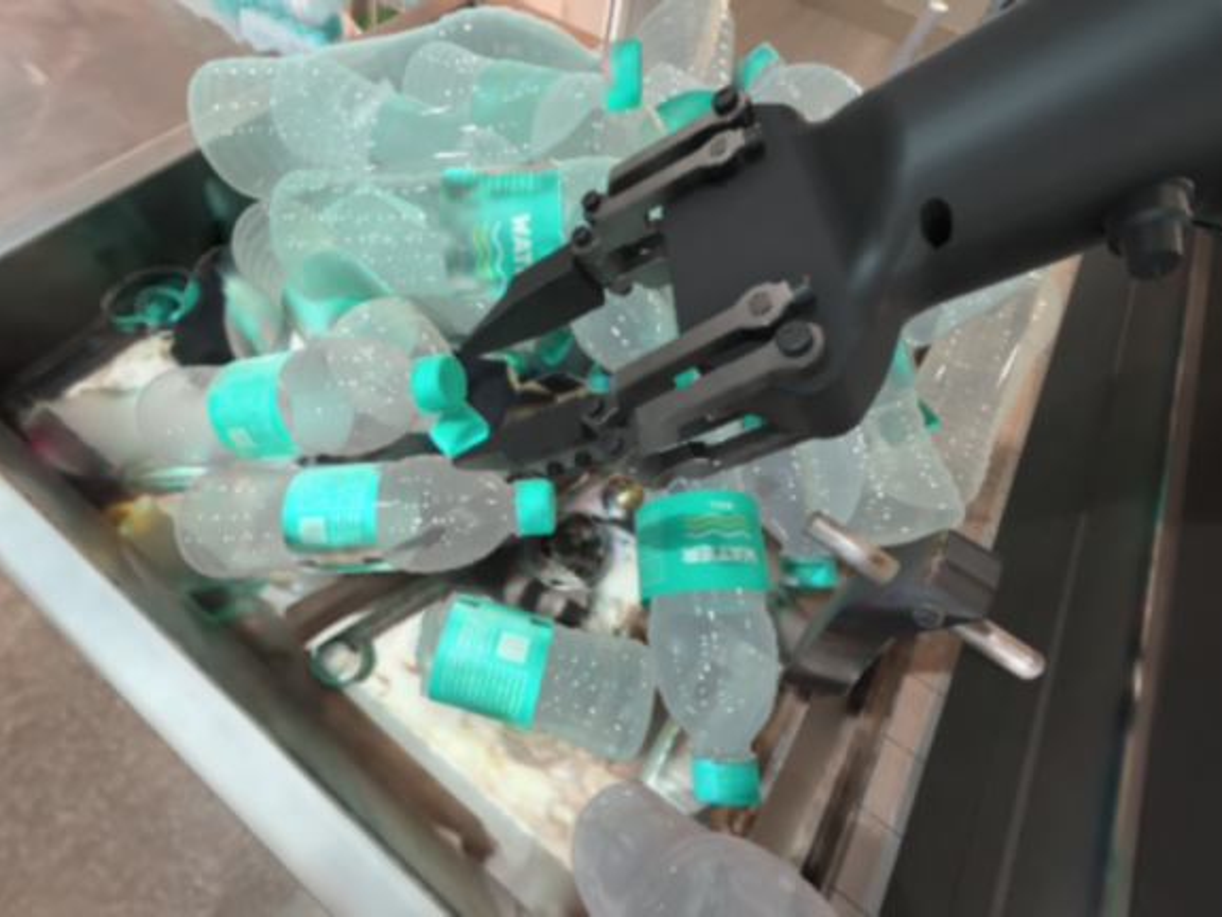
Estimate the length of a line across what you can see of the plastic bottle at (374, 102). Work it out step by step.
Physical size: about 23.4 cm
Endpoints: (191, 127), (602, 71)
Size in the image = sqrt((602 - 191)^2 + (127 - 71)^2) = 415 px
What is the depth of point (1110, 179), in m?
0.083
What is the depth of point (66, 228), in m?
0.340
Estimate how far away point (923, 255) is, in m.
0.097
